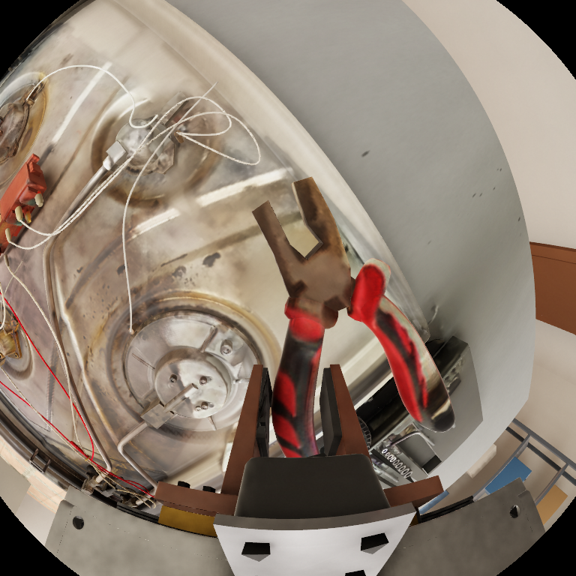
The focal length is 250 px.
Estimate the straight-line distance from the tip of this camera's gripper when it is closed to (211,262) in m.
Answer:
0.107

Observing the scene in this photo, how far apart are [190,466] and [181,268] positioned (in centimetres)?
21.6

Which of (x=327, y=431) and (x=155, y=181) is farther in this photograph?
(x=155, y=181)

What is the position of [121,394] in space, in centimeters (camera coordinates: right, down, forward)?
(-15.4, 9.8, 17.4)

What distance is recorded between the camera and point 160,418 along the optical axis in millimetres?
173

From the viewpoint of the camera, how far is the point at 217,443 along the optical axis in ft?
0.685

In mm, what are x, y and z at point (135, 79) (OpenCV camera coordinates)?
(-124, -169, 119)

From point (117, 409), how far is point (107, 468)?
0.080 metres

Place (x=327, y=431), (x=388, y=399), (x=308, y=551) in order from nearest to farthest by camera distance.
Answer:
(x=308, y=551)
(x=327, y=431)
(x=388, y=399)

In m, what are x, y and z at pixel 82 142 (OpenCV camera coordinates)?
(-0.164, -0.116, 0.122)

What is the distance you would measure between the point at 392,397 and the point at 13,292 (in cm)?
42.3

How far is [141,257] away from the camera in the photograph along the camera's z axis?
16.0 cm

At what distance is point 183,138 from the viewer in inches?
5.72

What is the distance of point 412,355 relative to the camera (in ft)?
0.314

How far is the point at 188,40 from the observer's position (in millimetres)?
106

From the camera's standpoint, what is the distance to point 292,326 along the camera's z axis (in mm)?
105

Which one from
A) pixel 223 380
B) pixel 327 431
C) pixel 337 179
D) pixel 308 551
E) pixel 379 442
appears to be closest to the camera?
pixel 308 551

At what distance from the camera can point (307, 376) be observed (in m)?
0.102

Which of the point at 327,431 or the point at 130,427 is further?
the point at 130,427

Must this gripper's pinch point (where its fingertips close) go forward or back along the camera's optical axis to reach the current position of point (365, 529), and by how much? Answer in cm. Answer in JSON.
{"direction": "back", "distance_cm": 9.0}

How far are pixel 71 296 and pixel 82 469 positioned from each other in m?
0.254

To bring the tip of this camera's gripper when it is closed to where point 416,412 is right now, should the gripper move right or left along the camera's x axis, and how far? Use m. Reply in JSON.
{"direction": "right", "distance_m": 0.059}

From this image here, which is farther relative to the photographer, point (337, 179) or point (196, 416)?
point (196, 416)

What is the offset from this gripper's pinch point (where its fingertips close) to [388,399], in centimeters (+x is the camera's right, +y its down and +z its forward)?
(11.5, 8.6, 14.3)

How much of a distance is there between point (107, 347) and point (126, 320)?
0.033m

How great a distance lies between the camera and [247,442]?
70 millimetres

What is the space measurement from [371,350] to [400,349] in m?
0.112
